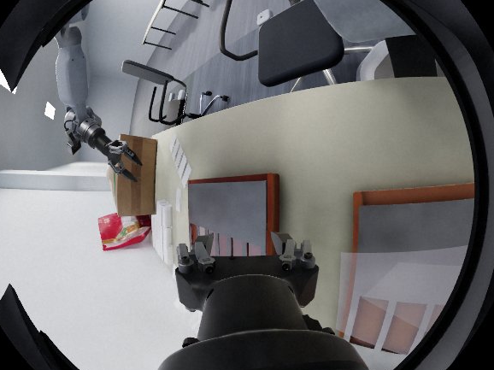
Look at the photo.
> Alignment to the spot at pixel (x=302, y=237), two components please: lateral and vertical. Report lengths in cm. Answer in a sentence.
The alignment correction needed for the spot at pixel (x=302, y=237) in the gripper's frame is 8.6 cm right and 1.6 cm down.
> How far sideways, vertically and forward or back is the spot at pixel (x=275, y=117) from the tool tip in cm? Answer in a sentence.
The end effector reaches the spot at pixel (x=275, y=117) with its fingertips after moving 5.6 cm right, 16.3 cm up and 7.6 cm forward.
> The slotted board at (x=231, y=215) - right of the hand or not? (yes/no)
no
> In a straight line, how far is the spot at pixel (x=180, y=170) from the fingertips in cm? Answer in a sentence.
Measured at the fingertips, my distance to the spot at pixel (x=180, y=170) is 43.6 cm.
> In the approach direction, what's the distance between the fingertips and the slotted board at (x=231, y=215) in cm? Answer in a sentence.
Depth-wise, along the approach, the slotted board at (x=231, y=215) lies in front of the fingers by 13.1 cm.
